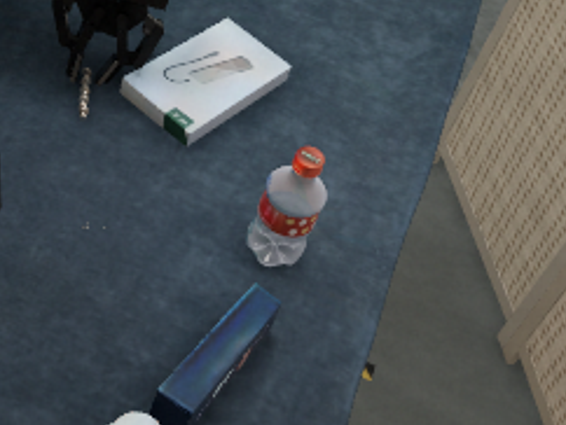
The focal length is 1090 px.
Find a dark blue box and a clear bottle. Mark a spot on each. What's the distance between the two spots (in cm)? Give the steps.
Dark blue box: pixel (225, 346), depth ≈ 101.5 cm
Clear bottle: pixel (300, 197), depth ≈ 108.4 cm
Offset in the image plane ≈ 15.3 cm
Depth offset = 108.4 − 101.5 = 6.9 cm
Total distance = √(offset in the image plane² + depth offset²) = √(15.3² + 6.9²) = 16.8 cm
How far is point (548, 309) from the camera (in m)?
1.930
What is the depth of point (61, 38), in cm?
123.8
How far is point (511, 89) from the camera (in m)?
2.083
